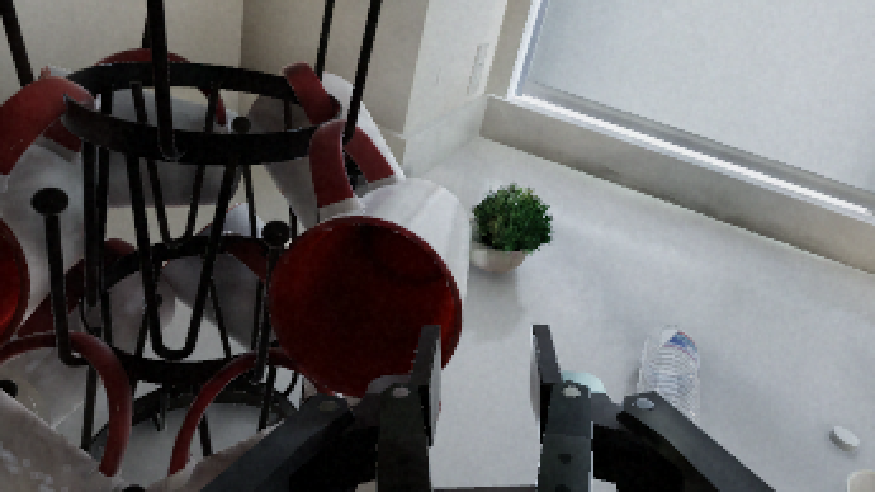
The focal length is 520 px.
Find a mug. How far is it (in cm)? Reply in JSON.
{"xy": [396, 254], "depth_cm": 33.6}
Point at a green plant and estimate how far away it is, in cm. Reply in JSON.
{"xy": [503, 234], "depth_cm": 72.4}
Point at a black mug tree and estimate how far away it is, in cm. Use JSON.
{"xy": [242, 150], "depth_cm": 23.1}
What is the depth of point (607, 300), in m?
0.78
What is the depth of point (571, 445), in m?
0.12
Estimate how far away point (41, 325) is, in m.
0.30
